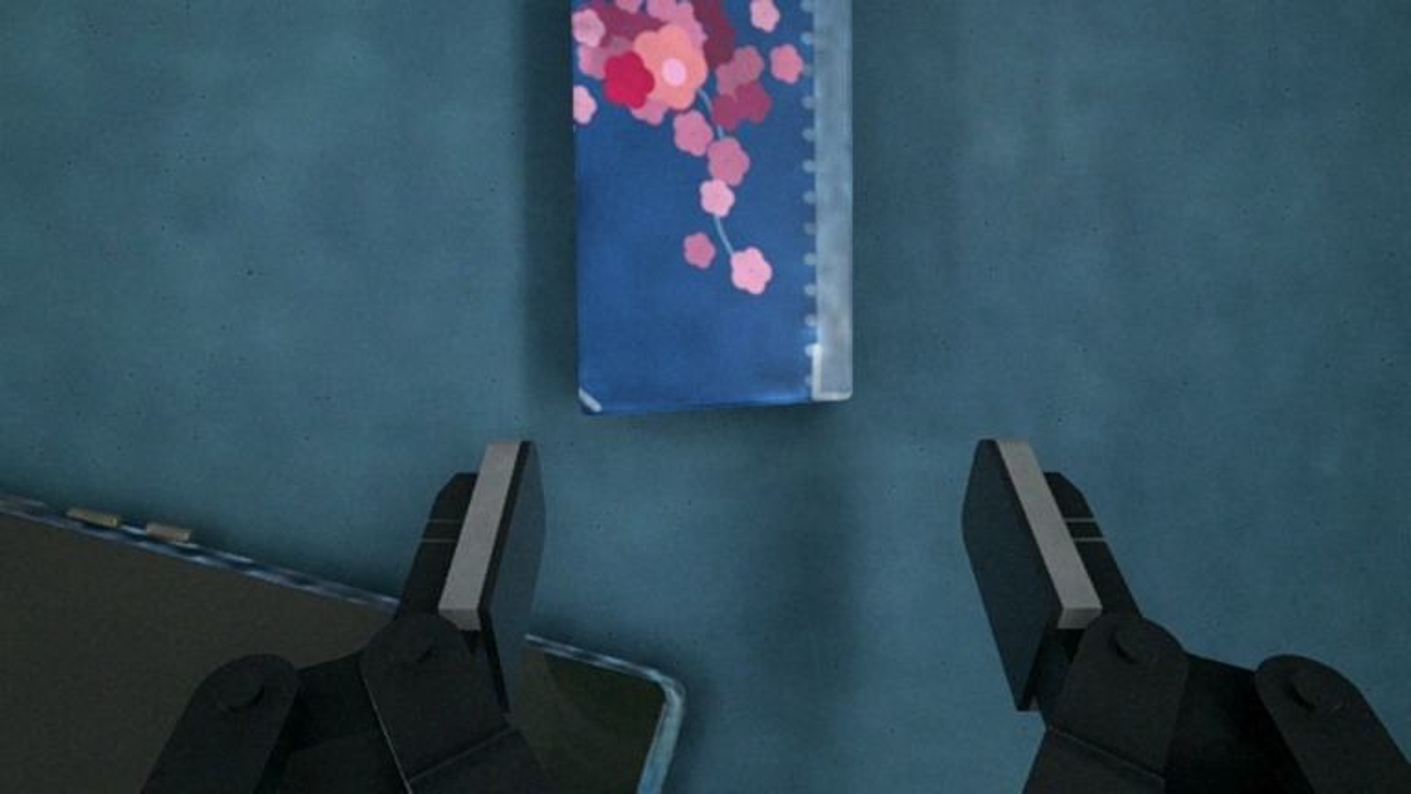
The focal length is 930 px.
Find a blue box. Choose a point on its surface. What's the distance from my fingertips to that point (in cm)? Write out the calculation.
Where the fingertips would meet: at (754, 475), depth: about 15.7 cm
Blue box: at (757, 307), depth: about 16.4 cm
Forward = object depth - fingertip depth = 16.4 - 15.7 = 0.7 cm
Right of the fingertips: about 0.1 cm
Down from the fingertips: about -2.9 cm
Distance = sqrt(forward^2 + right^2 + down^2) = sqrt(0.7^2 + 0.1^2 + (-2.9)^2) = 3.0 cm
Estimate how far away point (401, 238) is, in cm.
19.4
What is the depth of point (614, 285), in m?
0.16
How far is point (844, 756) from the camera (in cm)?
20.6
